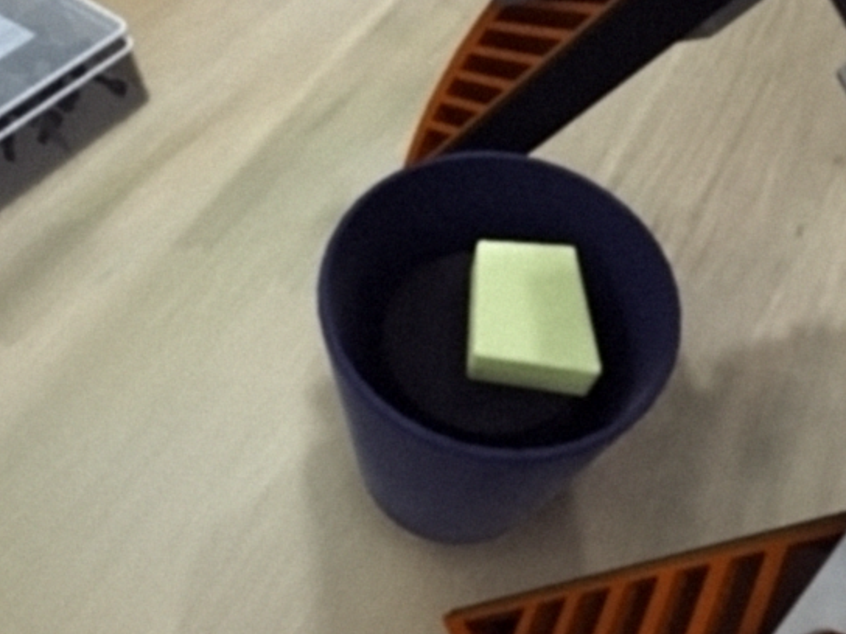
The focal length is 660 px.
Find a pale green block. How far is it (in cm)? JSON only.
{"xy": [515, 288], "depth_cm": 14.0}
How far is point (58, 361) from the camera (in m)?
0.215
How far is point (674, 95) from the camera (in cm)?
29.8
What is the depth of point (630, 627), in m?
0.105
